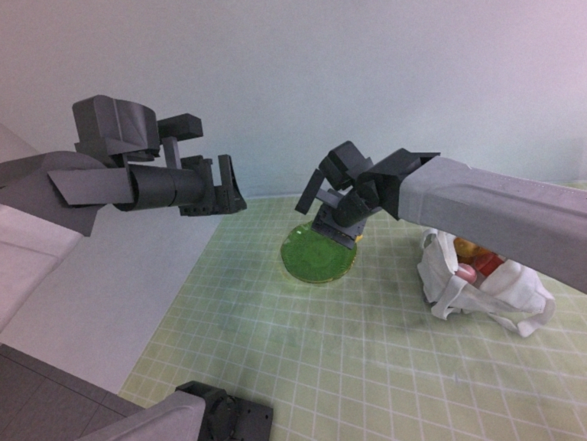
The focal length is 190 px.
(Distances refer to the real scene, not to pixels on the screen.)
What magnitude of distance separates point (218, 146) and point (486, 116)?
840 mm

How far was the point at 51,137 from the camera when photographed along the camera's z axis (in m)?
0.876

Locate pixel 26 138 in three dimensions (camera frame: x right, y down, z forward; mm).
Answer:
(-1296, -395, 917)

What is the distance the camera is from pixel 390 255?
1.820 ft

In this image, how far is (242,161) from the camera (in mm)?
769

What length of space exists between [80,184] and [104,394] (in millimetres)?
1797

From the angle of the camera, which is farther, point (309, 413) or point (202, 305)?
point (202, 305)

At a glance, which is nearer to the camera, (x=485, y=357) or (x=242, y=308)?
(x=485, y=357)

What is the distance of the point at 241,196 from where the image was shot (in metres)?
0.382

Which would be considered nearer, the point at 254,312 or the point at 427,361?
the point at 427,361

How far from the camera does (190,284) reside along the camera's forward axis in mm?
650

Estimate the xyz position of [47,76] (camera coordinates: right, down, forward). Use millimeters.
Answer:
(-857, -498, 657)

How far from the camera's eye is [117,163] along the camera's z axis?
0.211m

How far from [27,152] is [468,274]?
6.761 ft

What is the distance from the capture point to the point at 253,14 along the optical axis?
17.43 inches

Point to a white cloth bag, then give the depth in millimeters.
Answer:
[514, 283], 361 millimeters

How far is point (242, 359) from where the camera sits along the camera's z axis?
0.466 meters

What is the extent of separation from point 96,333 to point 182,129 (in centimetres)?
76.7
